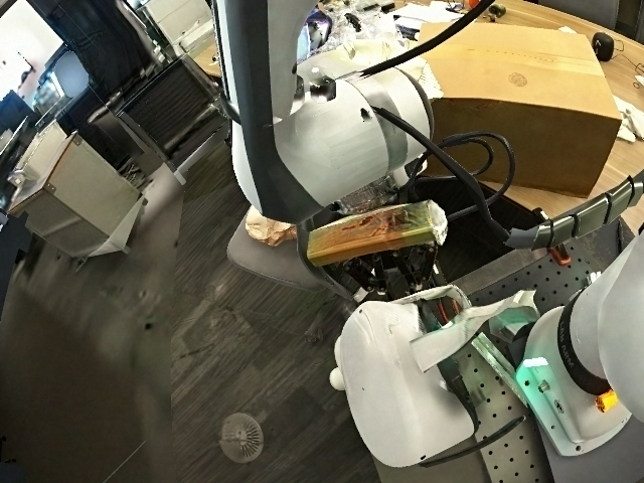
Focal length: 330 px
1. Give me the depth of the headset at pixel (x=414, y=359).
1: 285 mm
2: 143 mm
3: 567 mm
1
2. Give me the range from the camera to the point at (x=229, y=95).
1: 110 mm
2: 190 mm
2
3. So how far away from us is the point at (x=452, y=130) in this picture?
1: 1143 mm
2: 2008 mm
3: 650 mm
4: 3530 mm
3
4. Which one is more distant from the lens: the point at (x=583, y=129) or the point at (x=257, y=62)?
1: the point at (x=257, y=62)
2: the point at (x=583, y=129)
2
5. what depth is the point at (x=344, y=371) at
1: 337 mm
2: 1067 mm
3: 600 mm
1
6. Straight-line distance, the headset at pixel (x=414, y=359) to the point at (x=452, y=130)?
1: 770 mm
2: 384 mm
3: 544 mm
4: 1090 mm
3
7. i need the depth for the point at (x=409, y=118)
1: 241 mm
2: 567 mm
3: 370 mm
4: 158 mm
1
